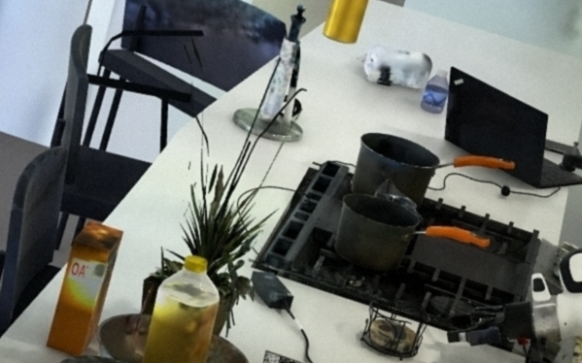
the orange carton near (90, 246) distance from the spot at (449, 222) = 5.1 feet
the potted plant near (218, 233) distance from the open laptop near (516, 129) = 6.1 feet
the spot at (462, 281) distance from the oil bottle near (173, 351) = 3.7 feet
the gray pot near (383, 230) distance from the spot at (314, 192) = 1.5 feet
the spot at (224, 287) distance from the spot at (139, 176) = 5.5 feet
